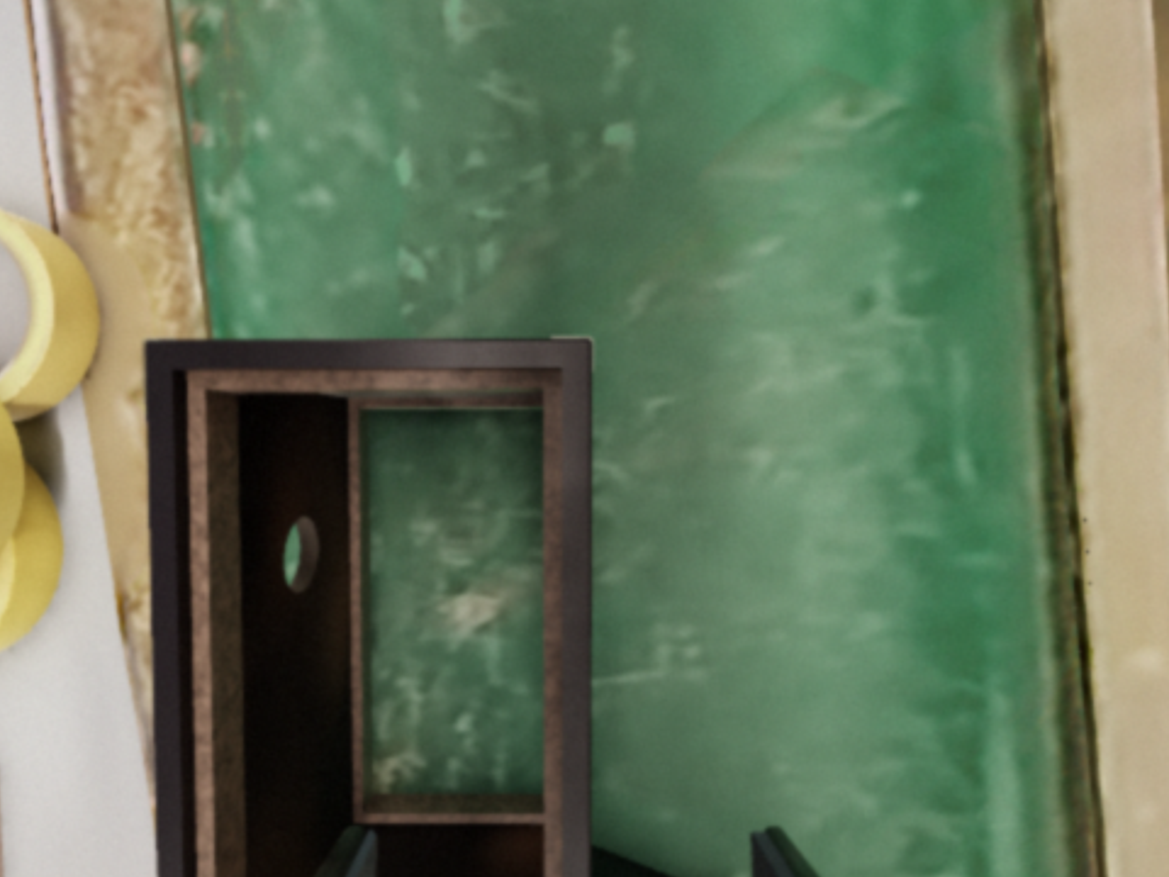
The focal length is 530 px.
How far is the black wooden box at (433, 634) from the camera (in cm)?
13.0
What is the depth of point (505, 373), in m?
0.133
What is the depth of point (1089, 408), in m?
0.252
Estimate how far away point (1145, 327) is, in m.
0.251
